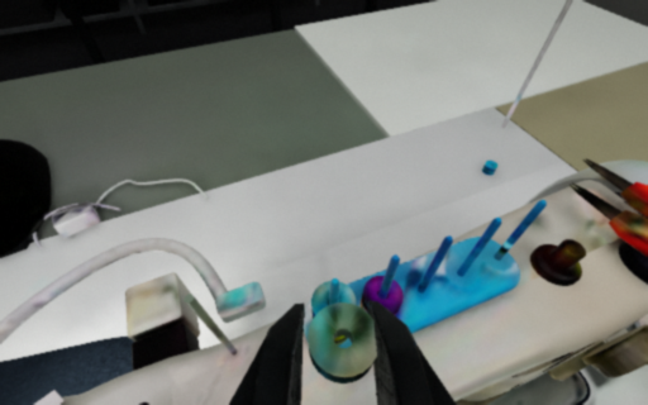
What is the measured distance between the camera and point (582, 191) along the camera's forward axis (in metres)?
0.223

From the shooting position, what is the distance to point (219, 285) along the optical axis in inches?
8.34

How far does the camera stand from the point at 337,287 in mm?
132

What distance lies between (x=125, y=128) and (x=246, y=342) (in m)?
0.638

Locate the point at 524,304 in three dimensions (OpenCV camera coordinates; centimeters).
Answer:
(11.5, 5.8, 18.5)

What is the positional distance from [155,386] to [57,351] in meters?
0.326

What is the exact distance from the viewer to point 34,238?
18.52 inches

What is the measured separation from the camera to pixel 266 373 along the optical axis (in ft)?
0.233

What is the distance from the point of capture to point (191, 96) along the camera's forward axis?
2.380ft

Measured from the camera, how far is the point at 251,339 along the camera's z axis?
177 mm

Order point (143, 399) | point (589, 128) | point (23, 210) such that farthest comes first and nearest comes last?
point (589, 128)
point (23, 210)
point (143, 399)

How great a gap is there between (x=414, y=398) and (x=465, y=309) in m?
0.131

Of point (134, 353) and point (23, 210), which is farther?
point (23, 210)

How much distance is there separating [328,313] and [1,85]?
1.044 meters

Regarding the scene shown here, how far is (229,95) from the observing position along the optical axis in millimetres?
729

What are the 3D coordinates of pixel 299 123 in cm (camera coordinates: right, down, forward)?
(-5.1, -16.3, 66.5)

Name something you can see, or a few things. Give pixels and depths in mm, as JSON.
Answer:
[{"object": "blue bobbin rack", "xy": [425, 301], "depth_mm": 182}, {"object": "white charger", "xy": [61, 220], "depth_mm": 466}, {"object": "pale green bobbin", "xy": [362, 347], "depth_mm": 91}, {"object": "thread snips", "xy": [637, 198], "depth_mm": 214}, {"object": "cyan lamp", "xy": [246, 294], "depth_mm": 208}]

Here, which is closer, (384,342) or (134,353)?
(384,342)
